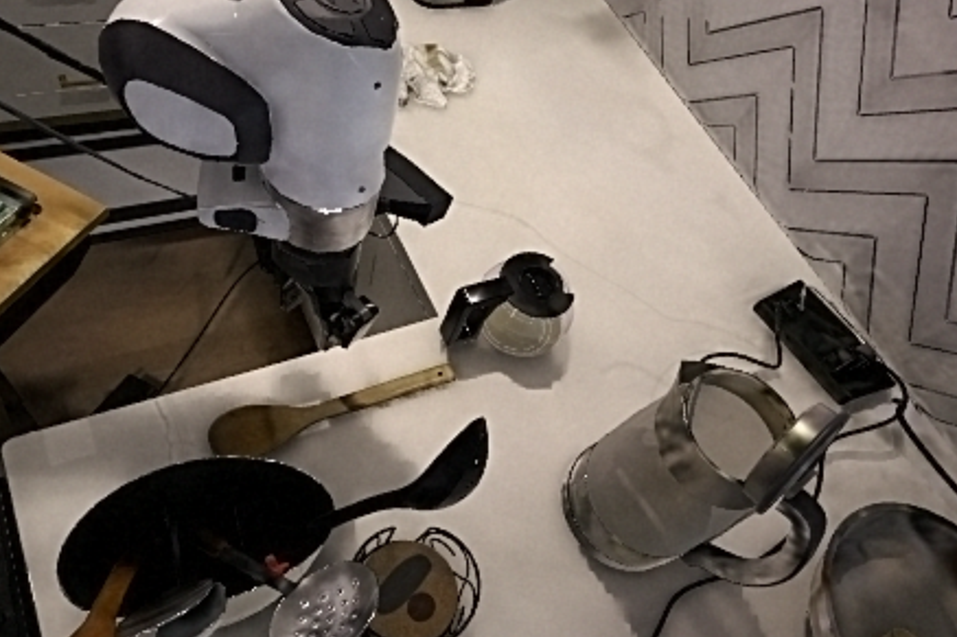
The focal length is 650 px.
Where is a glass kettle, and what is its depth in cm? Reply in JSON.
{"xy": [675, 480], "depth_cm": 58.2}
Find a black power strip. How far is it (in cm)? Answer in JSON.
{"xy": [815, 338], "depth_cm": 95.0}
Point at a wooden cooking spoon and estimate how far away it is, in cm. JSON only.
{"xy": [263, 427], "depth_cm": 72.2}
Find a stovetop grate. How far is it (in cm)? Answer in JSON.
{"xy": [1, 618], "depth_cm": 56.6}
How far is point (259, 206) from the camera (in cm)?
45.8
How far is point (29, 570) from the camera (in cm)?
61.3
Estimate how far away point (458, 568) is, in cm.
70.4
